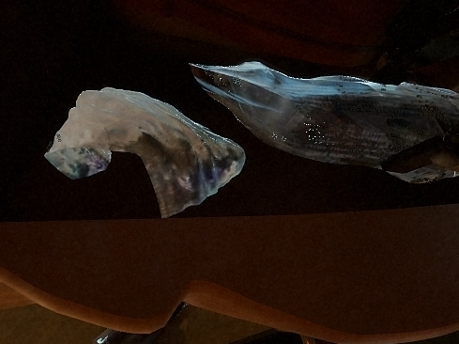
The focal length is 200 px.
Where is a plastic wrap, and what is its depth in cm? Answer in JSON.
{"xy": [208, 157], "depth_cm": 13.9}
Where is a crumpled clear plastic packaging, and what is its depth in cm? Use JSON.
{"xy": [331, 102], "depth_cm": 14.0}
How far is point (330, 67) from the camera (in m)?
0.377
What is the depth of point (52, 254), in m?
0.051
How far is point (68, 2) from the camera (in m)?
0.215
